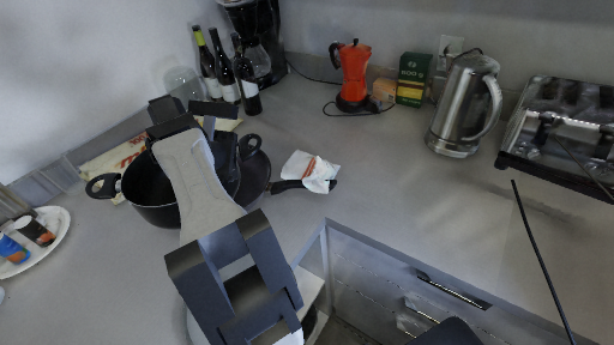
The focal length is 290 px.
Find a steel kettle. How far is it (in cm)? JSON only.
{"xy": [449, 129], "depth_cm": 82.5}
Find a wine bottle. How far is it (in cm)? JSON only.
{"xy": [242, 79], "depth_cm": 102.1}
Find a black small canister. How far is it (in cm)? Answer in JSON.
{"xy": [30, 223], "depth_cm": 72.2}
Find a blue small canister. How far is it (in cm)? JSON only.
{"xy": [12, 252], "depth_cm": 71.5}
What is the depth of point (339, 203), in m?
0.79
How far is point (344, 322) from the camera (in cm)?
142.6
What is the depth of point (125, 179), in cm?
63.9
